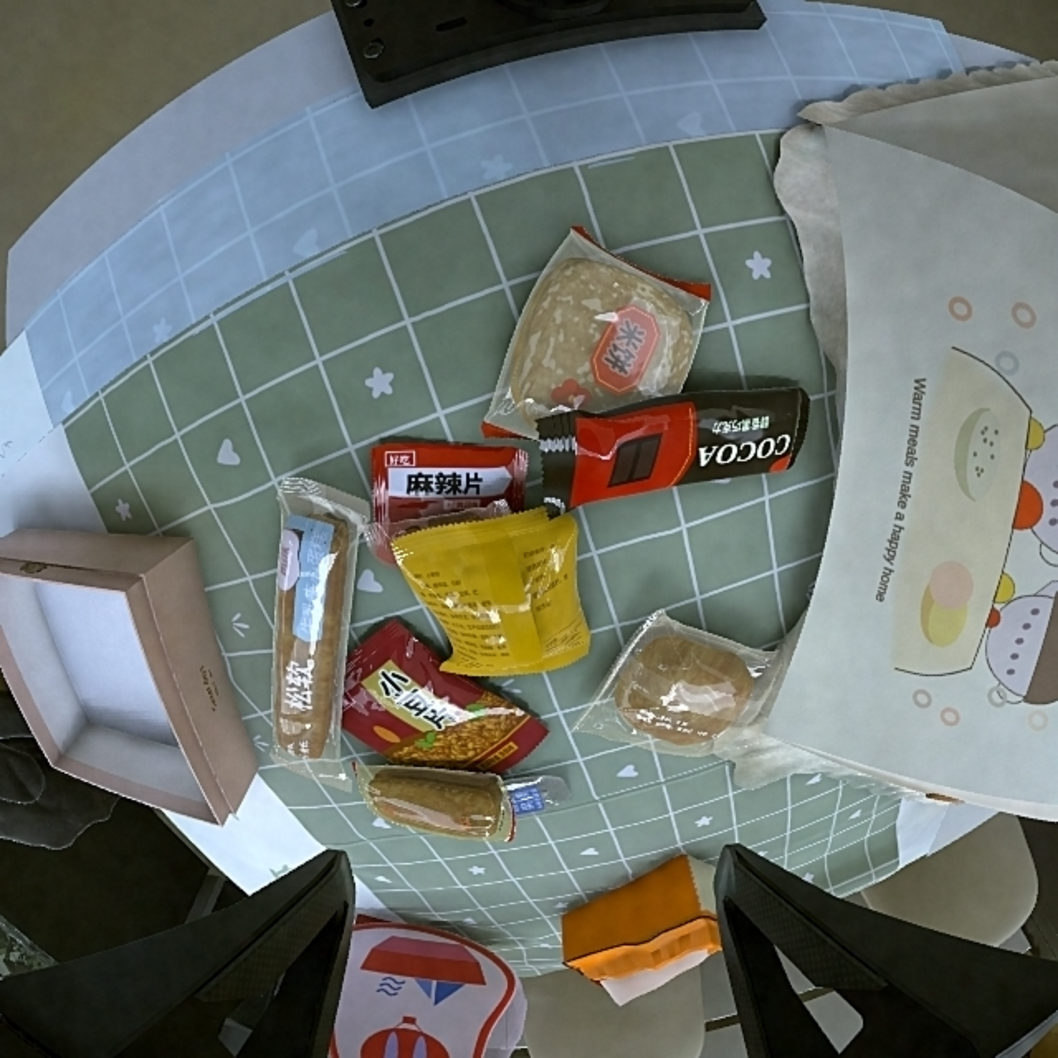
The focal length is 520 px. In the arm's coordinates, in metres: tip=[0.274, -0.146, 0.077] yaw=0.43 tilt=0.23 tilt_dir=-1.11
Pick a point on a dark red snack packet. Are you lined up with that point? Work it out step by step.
Dark red snack packet: pixel (419, 723)
Where the gripper would land: (531, 581)
Error right in the image ≈ -0.067 m
Error up in the image ≈ -0.111 m
Image right, in the arm's axes = (cos(yaw), sin(yaw)) = (cos(0.43), sin(0.43)) = (0.909, 0.417)
Image up, in the arm's axes = (-sin(yaw), cos(yaw)) = (-0.417, 0.909)
Move = error right × image right + error up × image up = -0.067 × (0.909, 0.417) + (-0.111) × (-0.417, 0.909) = (-0.015, -0.129) m
Target = tip + move = (0.274, -0.146) + (-0.015, -0.129) = (0.259, -0.275) m
Distance to move = √((-0.015)² + (-0.129)²) = 0.130 m
Lined up (within 0.02 m)? 0.130 ≥ 0.02, so no
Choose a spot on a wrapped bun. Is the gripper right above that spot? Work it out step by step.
Wrapped bun: pixel (658, 693)
Where the gripper would land: (531, 581)
Error right in the image ≈ 0.066 m
Error up in the image ≈ -0.064 m
Image right, in the arm's axes = (cos(yaw), sin(yaw)) = (cos(0.43), sin(0.43)) = (0.909, 0.417)
Image up, in the arm's axes = (-sin(yaw), cos(yaw)) = (-0.417, 0.909)
Move = error right × image right + error up × image up = 0.066 × (0.909, 0.417) + (-0.064) × (-0.417, 0.909) = (0.087, -0.031) m
Target = tip + move = (0.274, -0.146) + (0.087, -0.031) = (0.361, -0.177) m
Distance to move = √(0.087² + (-0.031)²) = 0.092 m
Lined up (within 0.02 m)? 0.092 ≥ 0.02, so no
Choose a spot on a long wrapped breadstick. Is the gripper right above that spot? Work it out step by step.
Long wrapped breadstick: pixel (329, 523)
Where the gripper would land: (531, 581)
Error right in the image ≈ -0.095 m
Error up in the image ≈ 0.024 m
Image right, in the arm's axes = (cos(yaw), sin(yaw)) = (cos(0.43), sin(0.43)) = (0.909, 0.417)
Image up, in the arm's axes = (-sin(yaw), cos(yaw)) = (-0.417, 0.909)
Move = error right × image right + error up × image up = -0.095 × (0.909, 0.417) + 0.024 × (-0.417, 0.909) = (-0.096, -0.018) m
Target = tip + move = (0.274, -0.146) + (-0.096, -0.018) = (0.178, -0.164) m
Distance to move = √((-0.096)² + (-0.018)²) = 0.098 m
Lined up (within 0.02 m)? 0.098 ≥ 0.02, so no
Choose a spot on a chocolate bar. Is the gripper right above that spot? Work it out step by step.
Chocolate bar: pixel (751, 425)
Where the gripper would land: (531, 581)
Error right in the image ≈ 0.103 m
Error up in the image ≈ 0.071 m
Image right, in the arm's axes = (cos(yaw), sin(yaw)) = (cos(0.43), sin(0.43)) = (0.909, 0.417)
Image up, in the arm's axes = (-sin(yaw), cos(yaw)) = (-0.417, 0.909)
Move = error right × image right + error up × image up = 0.103 × (0.909, 0.417) + 0.071 × (-0.417, 0.909) = (0.064, 0.107) m
Target = tip + move = (0.274, -0.146) + (0.064, 0.107) = (0.338, -0.039) m
Distance to move = √(0.064² + 0.107²) = 0.125 m
Lined up (within 0.02 m)? 0.125 ≥ 0.02, so no
